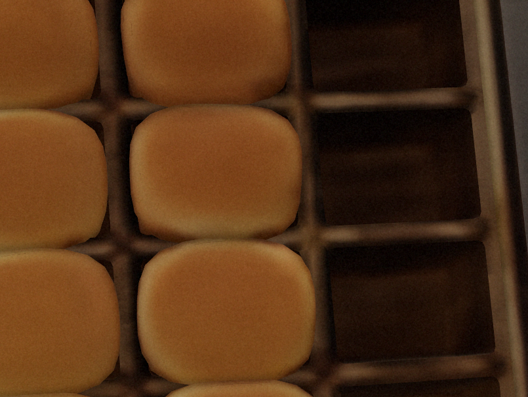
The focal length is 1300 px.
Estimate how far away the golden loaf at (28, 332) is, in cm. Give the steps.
Physical span ~ 4.8 cm
Edge pixels: (23, 249), (32, 394)
Span in pixels = sqrt((32 - 23)**2 + (394 - 249)**2) = 145 px
Depth = focal length * physical span / span in pixels = 1300 * 4.8 / 145 = 43.0 cm
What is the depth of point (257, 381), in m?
0.43
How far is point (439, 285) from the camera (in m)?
0.49
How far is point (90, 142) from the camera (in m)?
0.44
